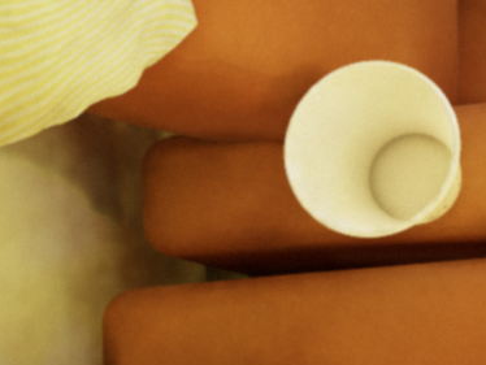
Q: Planning a pinch grasp: is the white paper cup narrower than the 7 in finger gap? Yes or no?
A: Yes
Q: Say the depth of the white paper cup. (in inches) Number only.
A: 22.9
